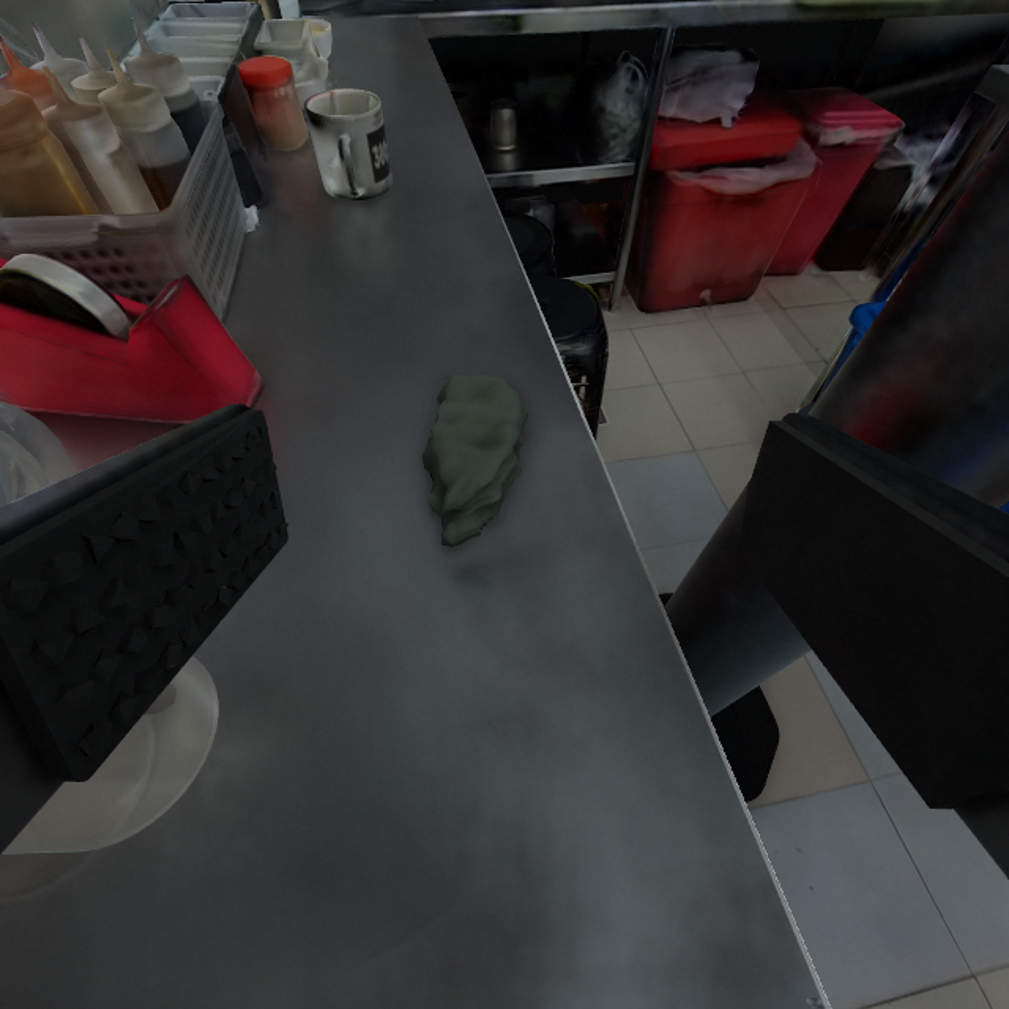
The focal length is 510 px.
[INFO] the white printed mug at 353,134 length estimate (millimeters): 132
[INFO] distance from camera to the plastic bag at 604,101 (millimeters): 1410
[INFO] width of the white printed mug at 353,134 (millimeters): 84
